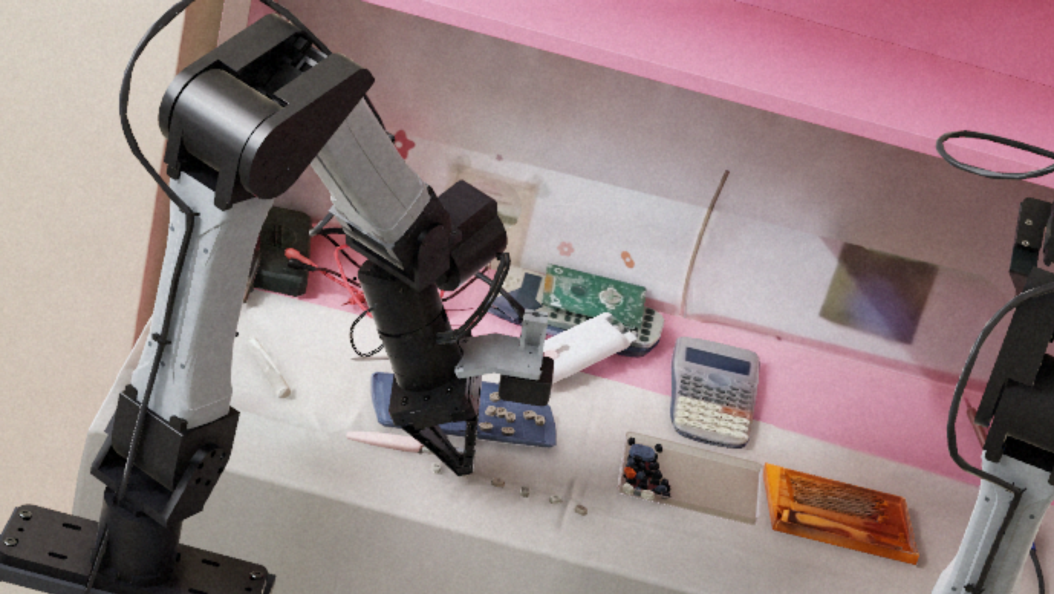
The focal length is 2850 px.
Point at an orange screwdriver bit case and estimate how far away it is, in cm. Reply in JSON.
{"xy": [822, 501], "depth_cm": 247.7}
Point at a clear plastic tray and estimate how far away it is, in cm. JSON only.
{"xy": [715, 495], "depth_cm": 245.7}
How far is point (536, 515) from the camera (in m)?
2.376
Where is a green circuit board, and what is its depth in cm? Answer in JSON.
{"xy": [580, 293], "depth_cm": 263.3}
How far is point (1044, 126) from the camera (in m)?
2.453
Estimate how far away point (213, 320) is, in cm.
206.2
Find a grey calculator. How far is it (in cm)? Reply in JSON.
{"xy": [713, 394], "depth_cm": 257.3}
